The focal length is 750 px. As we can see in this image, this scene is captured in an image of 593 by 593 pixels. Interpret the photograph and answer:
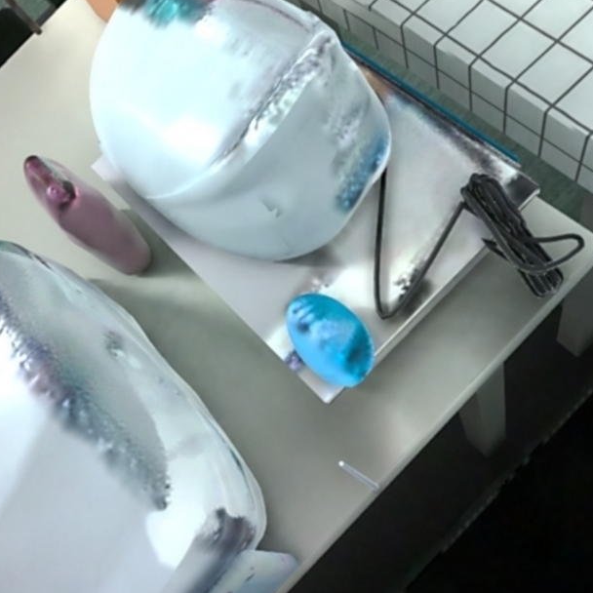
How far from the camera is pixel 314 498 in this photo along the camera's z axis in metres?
0.561

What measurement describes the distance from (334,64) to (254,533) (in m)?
0.311

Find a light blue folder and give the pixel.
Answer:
(237, 582)

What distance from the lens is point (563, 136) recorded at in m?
0.628

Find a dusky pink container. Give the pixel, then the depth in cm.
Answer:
(71,203), 53.8 cm

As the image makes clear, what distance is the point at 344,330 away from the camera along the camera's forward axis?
499mm

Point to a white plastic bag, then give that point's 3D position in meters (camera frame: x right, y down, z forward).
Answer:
(229,145), at (-0.043, -0.098, 0.482)

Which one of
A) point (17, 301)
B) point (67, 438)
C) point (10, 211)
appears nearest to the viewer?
point (67, 438)

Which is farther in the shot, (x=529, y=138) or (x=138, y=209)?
(x=529, y=138)

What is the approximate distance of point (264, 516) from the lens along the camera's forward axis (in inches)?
21.13

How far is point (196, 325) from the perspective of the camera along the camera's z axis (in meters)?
0.634

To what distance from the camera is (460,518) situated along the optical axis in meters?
1.164

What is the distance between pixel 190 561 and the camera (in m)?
0.432

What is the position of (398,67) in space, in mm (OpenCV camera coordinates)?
(209, -472, 1560)

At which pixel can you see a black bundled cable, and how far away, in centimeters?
(540, 262), 50.1 centimeters

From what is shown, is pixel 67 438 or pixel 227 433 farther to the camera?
pixel 227 433

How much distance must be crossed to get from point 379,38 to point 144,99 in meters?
0.297

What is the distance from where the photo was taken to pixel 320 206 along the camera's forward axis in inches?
19.70

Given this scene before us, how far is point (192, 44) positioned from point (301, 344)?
0.224 meters

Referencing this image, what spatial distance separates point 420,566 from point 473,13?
0.819 meters

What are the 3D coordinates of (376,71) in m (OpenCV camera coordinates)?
(0.064, -0.180, 0.604)
